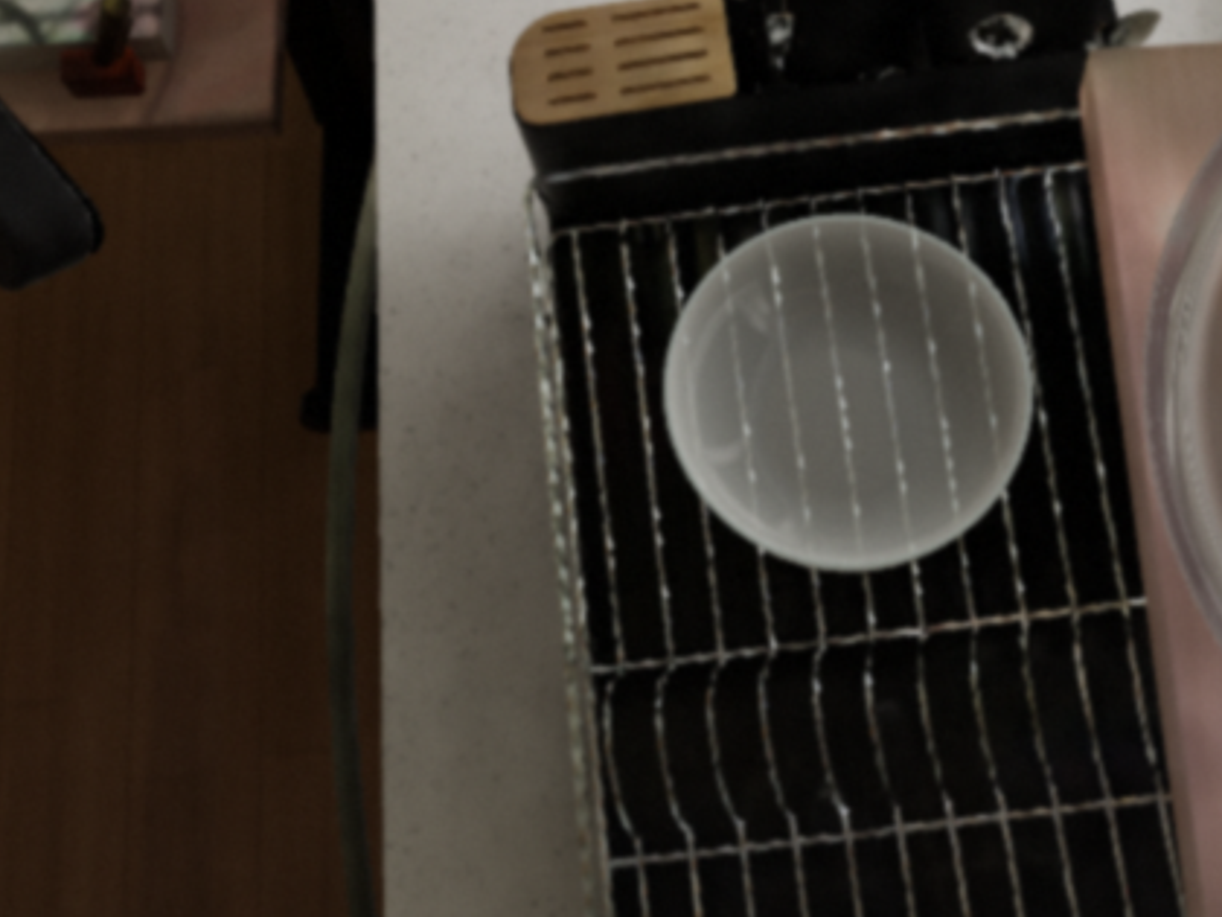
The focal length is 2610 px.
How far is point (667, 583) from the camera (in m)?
1.313
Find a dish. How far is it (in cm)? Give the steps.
Location: (787, 426)
Edge pixels: (718, 263), (976, 520)
Size in the image = sqrt((976 - 718)^2 + (520 - 263)^2) = 364 px
Physical size: about 17.7 cm
Depth = focal length * physical size / size in the image = 2610 * 17.7 / 364 = 126.9 cm
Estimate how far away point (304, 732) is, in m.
2.257
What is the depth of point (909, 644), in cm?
130.8
